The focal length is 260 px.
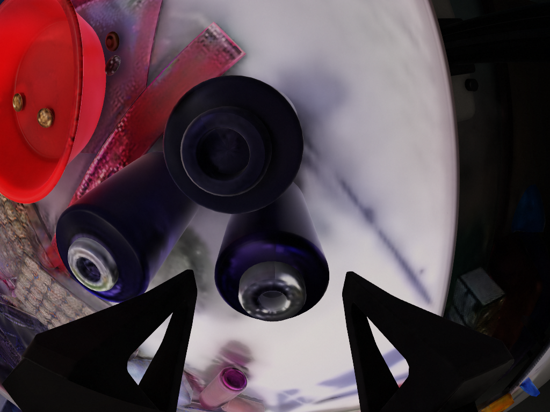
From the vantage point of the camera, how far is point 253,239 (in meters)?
0.093

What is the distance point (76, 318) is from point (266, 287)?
263mm

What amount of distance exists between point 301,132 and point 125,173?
9.6 centimetres

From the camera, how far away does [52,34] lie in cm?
11.5

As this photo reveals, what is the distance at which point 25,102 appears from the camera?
13.4cm

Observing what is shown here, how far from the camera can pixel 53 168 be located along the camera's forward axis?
14.7cm

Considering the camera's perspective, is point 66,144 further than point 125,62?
No

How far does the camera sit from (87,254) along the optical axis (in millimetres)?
83

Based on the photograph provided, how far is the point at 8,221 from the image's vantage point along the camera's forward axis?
168 millimetres

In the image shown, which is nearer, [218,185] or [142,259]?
[218,185]

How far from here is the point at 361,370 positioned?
3.16 inches

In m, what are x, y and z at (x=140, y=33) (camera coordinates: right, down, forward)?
(-0.089, -0.115, 0.127)

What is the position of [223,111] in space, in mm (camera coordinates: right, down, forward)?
(-14, -25, 64)

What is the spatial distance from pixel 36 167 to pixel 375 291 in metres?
0.250

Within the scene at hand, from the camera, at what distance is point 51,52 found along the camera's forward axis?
121 mm

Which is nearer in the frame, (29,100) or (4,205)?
(29,100)

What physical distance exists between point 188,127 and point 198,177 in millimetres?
14
